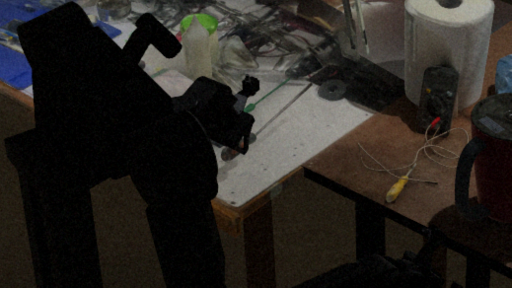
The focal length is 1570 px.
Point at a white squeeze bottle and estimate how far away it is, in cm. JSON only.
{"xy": [195, 56], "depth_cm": 335.9}
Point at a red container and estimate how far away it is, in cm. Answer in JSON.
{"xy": [489, 159], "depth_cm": 283.1}
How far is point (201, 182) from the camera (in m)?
2.346
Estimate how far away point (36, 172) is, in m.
2.459
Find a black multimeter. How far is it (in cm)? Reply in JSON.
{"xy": [436, 110], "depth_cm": 315.4}
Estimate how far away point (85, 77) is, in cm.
246.3
